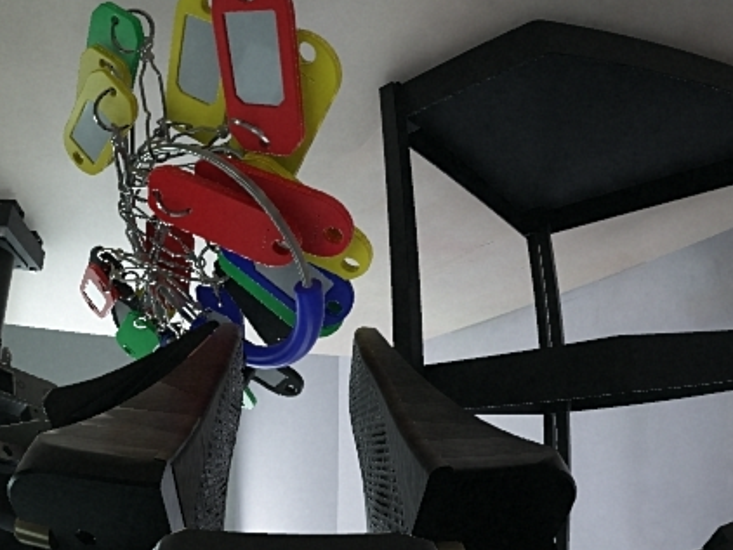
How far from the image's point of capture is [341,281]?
0.472 feet

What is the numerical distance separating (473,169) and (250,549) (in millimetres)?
335

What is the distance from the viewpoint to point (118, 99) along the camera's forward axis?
0.395 feet

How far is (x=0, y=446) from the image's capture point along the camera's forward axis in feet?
0.34

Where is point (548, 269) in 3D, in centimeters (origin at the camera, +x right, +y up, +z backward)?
(15.0, 0.6, -37.7)

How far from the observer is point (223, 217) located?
127 mm

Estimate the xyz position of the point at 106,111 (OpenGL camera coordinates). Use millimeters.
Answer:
(-78, 52, -125)

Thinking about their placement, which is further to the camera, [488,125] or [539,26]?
[488,125]

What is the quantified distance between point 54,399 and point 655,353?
21.8 cm

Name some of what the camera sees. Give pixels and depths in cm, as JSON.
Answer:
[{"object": "black rack", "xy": [542, 155], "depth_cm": 31.7}]

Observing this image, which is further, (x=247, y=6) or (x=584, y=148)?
(x=584, y=148)

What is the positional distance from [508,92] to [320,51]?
0.619ft

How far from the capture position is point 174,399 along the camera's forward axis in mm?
73

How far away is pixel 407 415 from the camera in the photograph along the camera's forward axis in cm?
7.6

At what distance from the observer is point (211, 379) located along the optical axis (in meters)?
0.08

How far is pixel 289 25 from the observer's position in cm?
9.5

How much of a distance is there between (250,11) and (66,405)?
140 mm

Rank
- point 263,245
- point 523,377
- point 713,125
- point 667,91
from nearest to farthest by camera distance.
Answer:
point 263,245, point 523,377, point 667,91, point 713,125
